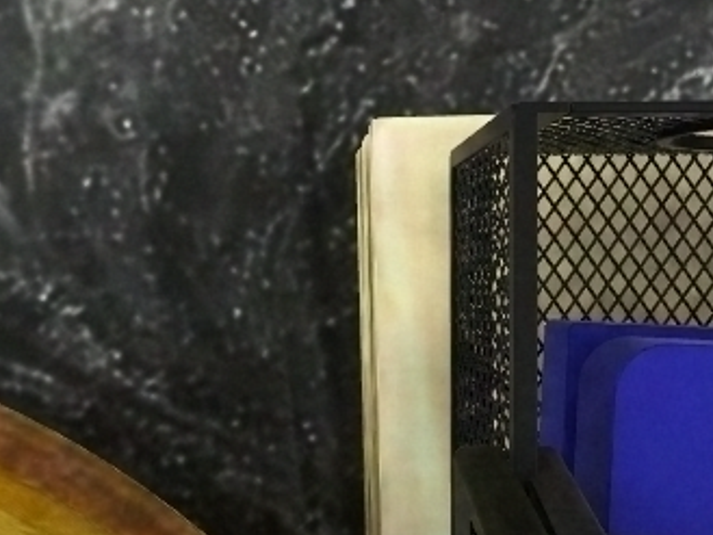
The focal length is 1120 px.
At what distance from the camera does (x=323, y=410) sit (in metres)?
0.297

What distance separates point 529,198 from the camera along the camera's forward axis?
0.159 m

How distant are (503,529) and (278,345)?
0.160m

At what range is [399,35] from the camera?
0.988 ft

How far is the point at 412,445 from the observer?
0.239m

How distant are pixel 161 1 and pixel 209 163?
0.045 m

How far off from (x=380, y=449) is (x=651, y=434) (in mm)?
74

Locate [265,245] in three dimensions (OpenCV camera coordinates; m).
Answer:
(-0.024, -0.006, 0.298)

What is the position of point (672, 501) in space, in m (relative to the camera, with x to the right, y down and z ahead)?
(0.049, 0.037, 0.178)

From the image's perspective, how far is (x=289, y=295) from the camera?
0.298m

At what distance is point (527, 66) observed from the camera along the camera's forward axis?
303 millimetres

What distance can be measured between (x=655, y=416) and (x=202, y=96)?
16.3 centimetres

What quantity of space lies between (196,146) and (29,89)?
0.155 feet

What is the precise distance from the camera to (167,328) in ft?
0.969

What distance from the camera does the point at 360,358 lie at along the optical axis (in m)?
0.298

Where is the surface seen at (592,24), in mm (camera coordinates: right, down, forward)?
(62, -64, 304)

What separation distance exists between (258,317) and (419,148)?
7.9cm

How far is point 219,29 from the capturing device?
0.979 ft
